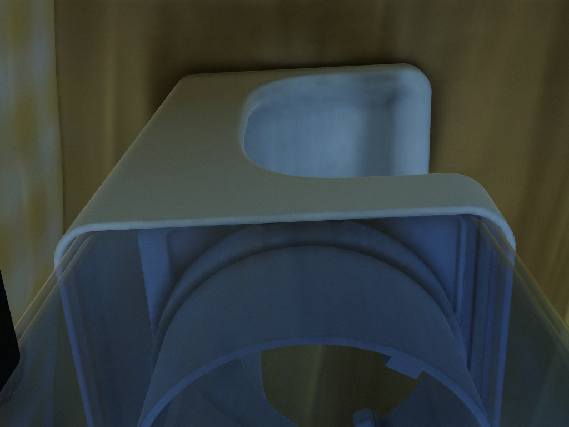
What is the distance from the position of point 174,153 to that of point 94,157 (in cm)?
15.9

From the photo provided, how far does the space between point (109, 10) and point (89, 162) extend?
81 millimetres

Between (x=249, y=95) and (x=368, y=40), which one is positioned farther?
(x=368, y=40)

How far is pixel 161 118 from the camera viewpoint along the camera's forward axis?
25.3 centimetres

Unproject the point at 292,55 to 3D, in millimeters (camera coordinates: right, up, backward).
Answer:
(4, 80, -331)

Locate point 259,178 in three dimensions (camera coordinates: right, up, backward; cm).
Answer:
(-0.7, 1.0, -18.3)

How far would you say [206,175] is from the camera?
0.188 metres

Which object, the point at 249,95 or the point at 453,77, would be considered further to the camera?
the point at 453,77

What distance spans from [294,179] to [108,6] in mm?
192

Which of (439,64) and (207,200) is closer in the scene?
(207,200)

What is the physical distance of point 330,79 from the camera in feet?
1.048

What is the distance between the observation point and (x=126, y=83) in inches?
13.27

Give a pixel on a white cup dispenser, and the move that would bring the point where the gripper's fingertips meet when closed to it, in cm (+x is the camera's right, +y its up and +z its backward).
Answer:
(284,120), offset (-0.2, 5.3, -25.7)

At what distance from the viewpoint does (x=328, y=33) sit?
327 millimetres

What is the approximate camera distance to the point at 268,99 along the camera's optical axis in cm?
31.0

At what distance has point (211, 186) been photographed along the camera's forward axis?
0.587ft

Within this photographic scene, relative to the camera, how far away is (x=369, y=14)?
1.062ft

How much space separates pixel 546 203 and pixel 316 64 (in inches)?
5.85
